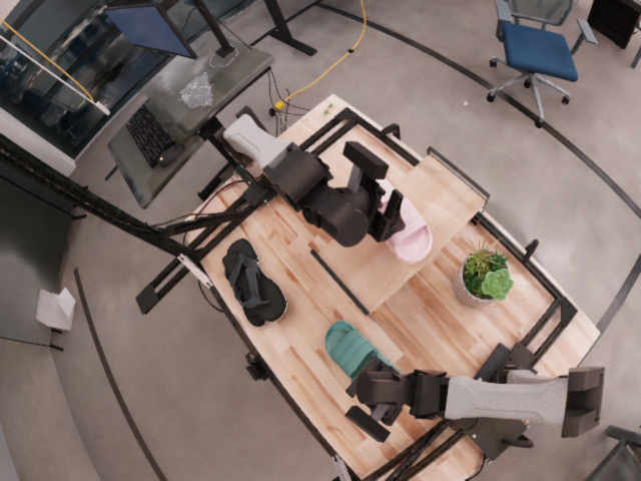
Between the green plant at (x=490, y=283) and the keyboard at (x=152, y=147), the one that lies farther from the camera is the keyboard.
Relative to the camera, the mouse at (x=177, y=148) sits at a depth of 112 cm.
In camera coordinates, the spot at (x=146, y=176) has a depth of 116 cm.
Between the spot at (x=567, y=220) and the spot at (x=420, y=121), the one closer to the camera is the spot at (x=567, y=220).
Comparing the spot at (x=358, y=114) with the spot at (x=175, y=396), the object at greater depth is the spot at (x=175, y=396).
